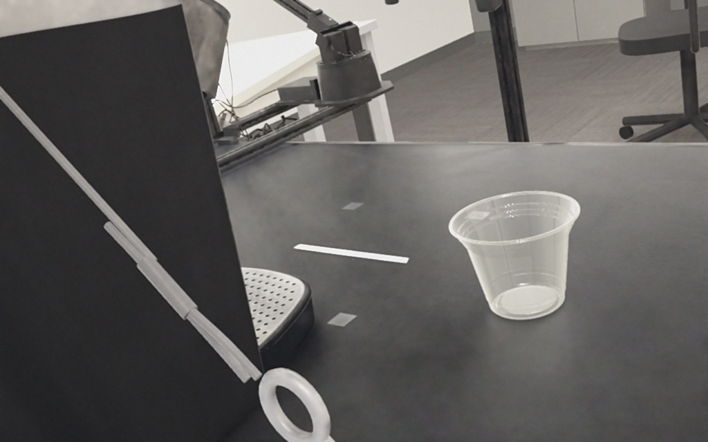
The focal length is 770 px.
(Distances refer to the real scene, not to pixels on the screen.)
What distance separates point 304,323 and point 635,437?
0.270 m

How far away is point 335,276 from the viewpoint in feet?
2.359

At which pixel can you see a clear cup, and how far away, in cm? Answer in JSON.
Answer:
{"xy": [510, 273], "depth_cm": 54.9}

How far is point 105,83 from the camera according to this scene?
41.4cm

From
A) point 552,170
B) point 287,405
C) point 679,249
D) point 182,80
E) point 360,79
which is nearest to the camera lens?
point 182,80

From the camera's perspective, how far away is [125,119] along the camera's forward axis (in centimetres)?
42.6

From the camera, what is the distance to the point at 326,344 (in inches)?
23.70

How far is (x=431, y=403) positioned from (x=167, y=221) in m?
0.204

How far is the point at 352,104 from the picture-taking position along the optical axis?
137.1cm

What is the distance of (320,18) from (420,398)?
97.6cm

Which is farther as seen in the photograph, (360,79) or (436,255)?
(360,79)

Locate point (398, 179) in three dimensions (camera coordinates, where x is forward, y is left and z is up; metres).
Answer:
(0.948, -0.055, 0.051)

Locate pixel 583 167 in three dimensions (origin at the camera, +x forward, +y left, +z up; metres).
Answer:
(0.843, -0.250, 0.059)

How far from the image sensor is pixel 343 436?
0.487 m

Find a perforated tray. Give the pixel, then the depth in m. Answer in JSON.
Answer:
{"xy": [300, 289], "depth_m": 0.631}

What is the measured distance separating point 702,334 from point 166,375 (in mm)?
344

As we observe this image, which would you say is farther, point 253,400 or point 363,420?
point 253,400

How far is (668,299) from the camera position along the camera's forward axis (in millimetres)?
553

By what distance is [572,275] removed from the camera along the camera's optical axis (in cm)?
61.9
